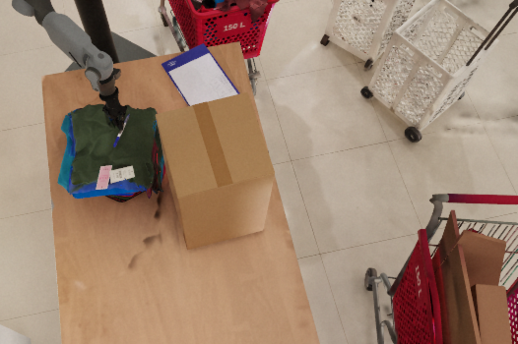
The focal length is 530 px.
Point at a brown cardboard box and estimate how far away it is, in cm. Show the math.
Location: (214, 169)
Edge pixels: (169, 182), (269, 156)
Apparent size = √((269 - 169)² + (182 - 156)²) = 103 px
Actual size ≈ 33.2 cm
Depth = focal length · actual size / apparent size = 530 · 33.2 / 103 = 170.8 cm
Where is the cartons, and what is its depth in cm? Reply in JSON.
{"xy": [486, 328], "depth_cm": 173.7}
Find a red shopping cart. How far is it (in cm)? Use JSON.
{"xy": [405, 309], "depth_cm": 222.0}
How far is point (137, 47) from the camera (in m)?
3.214
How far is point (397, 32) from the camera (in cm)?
278.5
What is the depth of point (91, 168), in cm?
209.7
